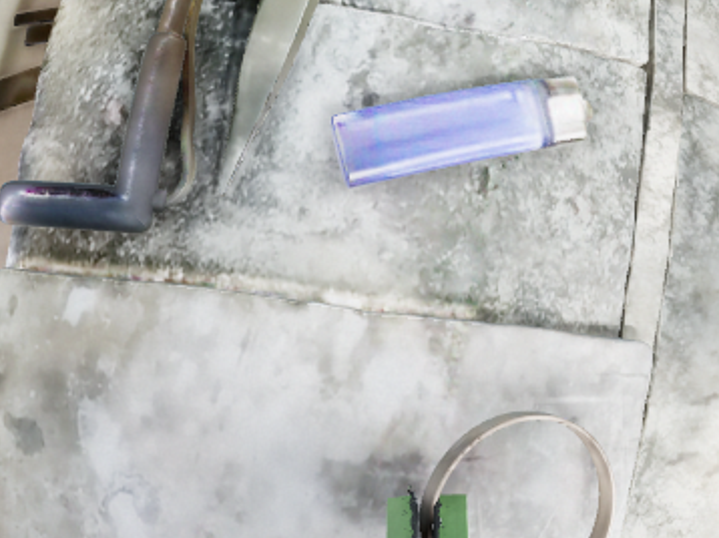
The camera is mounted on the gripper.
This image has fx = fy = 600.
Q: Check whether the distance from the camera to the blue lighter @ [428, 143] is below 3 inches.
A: No.
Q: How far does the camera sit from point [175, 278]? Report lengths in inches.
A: 7.2 inches.
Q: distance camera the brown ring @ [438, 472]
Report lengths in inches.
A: 5.8 inches.
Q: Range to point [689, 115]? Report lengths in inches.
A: 7.8 inches.
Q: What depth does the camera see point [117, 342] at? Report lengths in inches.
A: 6.6 inches.
